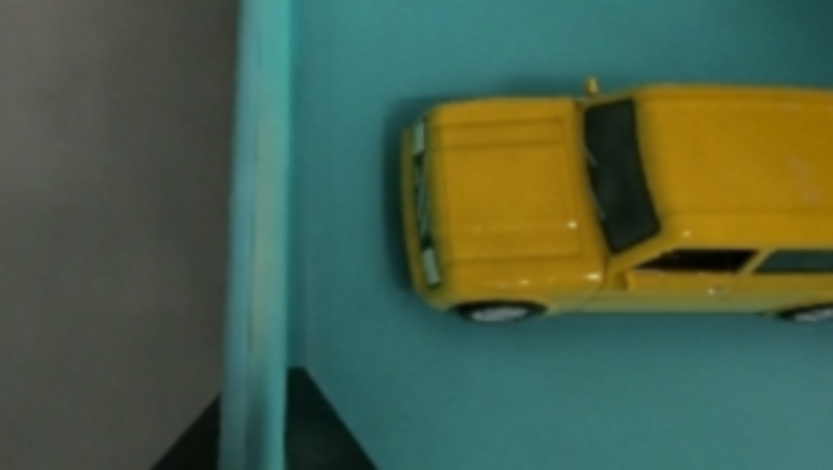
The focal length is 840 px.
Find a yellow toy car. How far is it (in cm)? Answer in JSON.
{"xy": [565, 181], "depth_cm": 16.5}
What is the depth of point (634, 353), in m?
0.178
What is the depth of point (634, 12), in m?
0.216
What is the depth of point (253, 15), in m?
0.082
